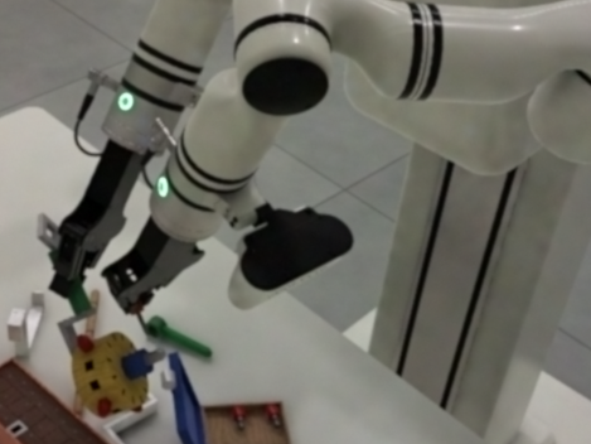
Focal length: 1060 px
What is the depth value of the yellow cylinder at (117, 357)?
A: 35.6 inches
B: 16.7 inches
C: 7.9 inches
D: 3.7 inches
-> A: 35.6 inches
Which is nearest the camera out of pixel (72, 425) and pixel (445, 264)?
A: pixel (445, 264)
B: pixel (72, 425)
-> B: pixel (72, 425)
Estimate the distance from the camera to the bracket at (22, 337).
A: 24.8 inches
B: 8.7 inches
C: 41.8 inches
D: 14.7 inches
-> C: 41.8 inches
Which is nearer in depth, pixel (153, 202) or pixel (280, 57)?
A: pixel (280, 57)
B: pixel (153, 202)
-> A: pixel (280, 57)
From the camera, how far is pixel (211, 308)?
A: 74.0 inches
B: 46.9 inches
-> B: 46.9 inches
